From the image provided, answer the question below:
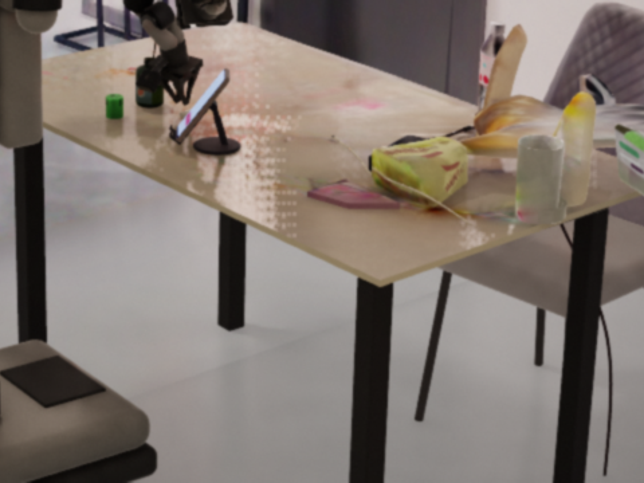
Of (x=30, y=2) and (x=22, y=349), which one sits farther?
(x=22, y=349)

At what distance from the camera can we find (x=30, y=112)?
420.5cm

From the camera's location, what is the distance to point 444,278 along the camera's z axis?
4.756 meters

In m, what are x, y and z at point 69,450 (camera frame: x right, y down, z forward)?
(-0.516, 0.426, 4.347)

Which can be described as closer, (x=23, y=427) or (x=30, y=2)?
(x=30, y=2)

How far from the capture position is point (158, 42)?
4411 mm

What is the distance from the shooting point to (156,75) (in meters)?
4.395

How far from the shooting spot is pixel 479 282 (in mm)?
4624

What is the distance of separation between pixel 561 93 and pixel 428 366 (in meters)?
0.728

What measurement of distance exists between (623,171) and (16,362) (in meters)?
1.404

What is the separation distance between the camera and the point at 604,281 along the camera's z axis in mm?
4528

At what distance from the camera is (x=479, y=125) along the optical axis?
4358mm

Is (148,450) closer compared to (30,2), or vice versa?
(30,2)

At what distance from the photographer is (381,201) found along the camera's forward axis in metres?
4.064

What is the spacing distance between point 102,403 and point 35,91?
2.304 feet

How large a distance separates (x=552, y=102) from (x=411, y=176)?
1.017 meters

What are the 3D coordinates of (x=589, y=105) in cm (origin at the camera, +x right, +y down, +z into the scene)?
(50.8, -25.9, 404.3)

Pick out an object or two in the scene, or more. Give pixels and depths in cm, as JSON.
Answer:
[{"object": "translucent cylindrical container", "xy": [549, 209], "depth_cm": 400.3}, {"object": "brown paper bag", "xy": [502, 78], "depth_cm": 434.8}, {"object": "flat pink slab", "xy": [368, 199], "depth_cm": 407.4}, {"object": "phone", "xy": [218, 82], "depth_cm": 429.3}, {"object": "yellow green package", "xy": [448, 171], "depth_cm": 412.6}]
